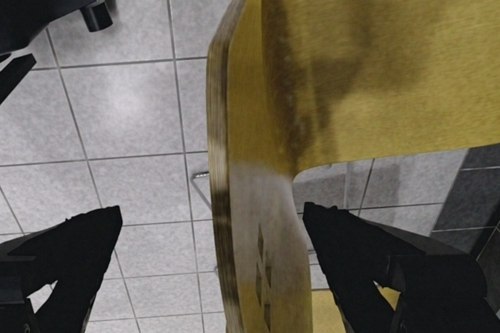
Describe the move, relative to the hand, that would put the fingertips at point (216, 40).

right: 0.3 centimeters, up: 6.6 centimeters, forward: 3.0 centimeters

Say the move that gets the fingers lined up with point (254, 53).

right: 3.2 centimeters, up: 3.6 centimeters

fingertips to point (254, 53), forward component along the tool axis only?

15.4 centimeters

